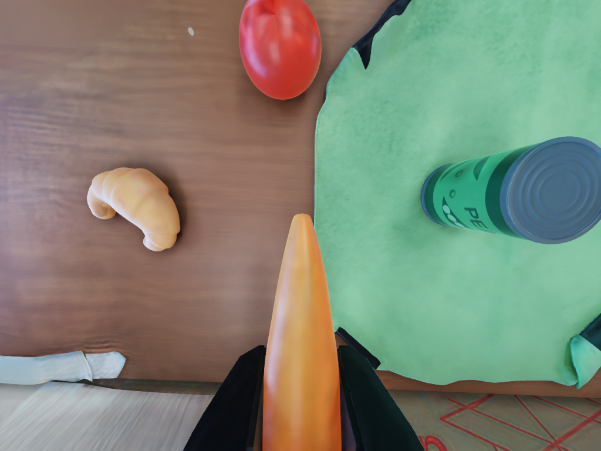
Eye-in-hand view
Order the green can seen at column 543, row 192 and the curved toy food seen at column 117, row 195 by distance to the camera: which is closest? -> The green can.
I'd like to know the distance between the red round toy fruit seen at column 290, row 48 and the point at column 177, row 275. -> 6.5 inches.
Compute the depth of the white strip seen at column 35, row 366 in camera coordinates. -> 6.2 inches.
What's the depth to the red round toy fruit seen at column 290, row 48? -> 3.7 inches.
